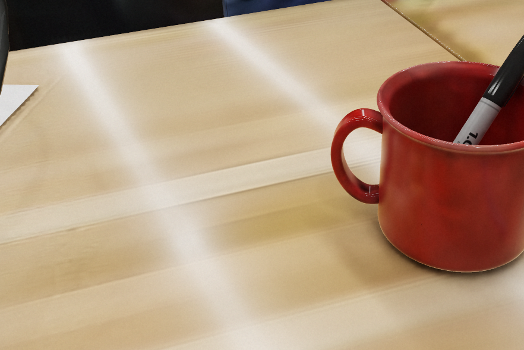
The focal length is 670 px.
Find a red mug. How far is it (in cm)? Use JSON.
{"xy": [474, 211], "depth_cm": 31.9}
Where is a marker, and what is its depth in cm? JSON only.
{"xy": [484, 116], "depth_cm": 34.7}
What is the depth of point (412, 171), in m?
0.325
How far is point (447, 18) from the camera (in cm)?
63.4
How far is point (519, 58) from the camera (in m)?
0.345
